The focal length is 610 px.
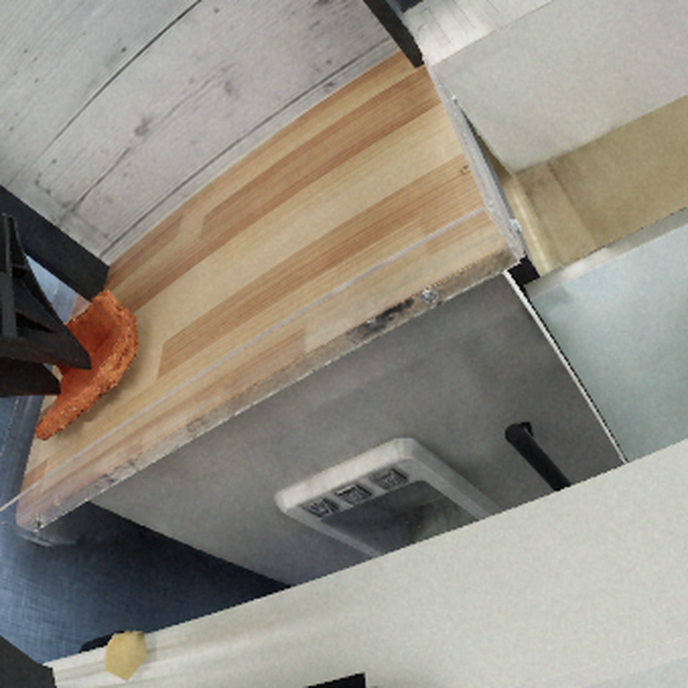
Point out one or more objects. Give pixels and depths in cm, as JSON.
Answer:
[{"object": "folded orange towel", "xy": [104, 317], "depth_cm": 40.2}]

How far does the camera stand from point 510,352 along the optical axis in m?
0.321

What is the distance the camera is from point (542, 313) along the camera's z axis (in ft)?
1.079

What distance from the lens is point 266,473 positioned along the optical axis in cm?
39.8

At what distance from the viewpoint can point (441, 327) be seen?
0.304 meters

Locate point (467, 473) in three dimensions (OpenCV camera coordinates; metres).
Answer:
(0.086, 0.090, 0.415)

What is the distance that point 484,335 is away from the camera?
31.0cm

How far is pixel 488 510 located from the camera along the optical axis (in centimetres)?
43.8

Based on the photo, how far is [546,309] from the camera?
32.7cm

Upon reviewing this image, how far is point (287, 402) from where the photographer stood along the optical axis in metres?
0.343
